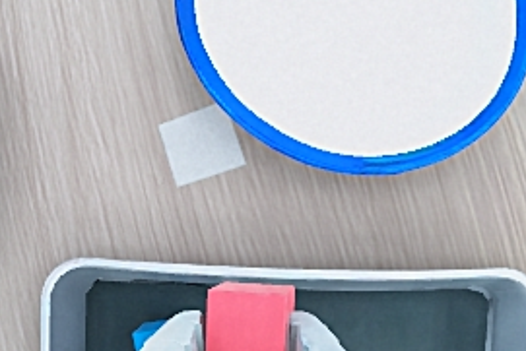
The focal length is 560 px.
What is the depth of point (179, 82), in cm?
23.2
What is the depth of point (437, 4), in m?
0.230
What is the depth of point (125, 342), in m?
0.212
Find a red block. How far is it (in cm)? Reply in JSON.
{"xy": [255, 340], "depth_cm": 13.1}
